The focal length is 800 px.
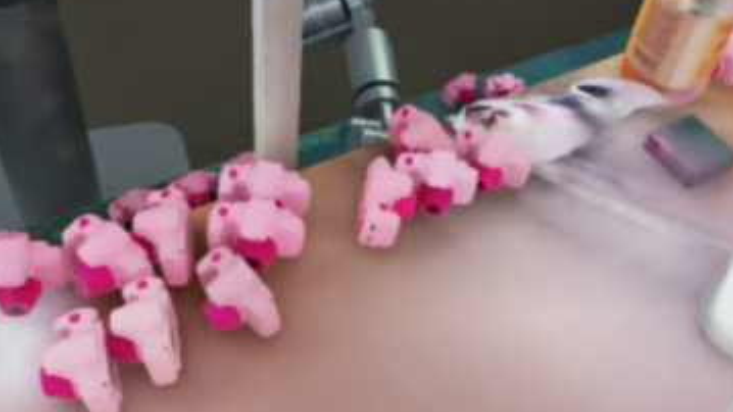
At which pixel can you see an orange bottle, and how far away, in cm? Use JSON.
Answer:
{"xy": [695, 41], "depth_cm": 83.9}

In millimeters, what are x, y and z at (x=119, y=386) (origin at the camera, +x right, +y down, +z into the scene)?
(-185, 136, 616)

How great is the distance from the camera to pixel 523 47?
3017mm

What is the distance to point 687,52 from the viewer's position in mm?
849

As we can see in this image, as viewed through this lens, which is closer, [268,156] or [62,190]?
[268,156]

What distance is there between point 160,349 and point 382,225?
8.43 inches

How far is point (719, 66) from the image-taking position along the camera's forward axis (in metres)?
0.928

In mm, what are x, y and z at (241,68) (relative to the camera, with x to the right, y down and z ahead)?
(-427, -474, 2784)

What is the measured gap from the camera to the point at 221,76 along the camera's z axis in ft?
9.006

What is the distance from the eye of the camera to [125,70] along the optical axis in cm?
272.2

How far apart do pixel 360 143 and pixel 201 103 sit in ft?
5.717

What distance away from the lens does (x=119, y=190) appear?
179.8 centimetres

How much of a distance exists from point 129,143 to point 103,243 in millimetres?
1319

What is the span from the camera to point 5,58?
127.2 centimetres

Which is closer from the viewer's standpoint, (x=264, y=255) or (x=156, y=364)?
(x=156, y=364)

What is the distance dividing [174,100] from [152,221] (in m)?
2.068

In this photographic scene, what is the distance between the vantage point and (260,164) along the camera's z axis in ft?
2.320

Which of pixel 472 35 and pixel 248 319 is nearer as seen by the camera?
pixel 248 319
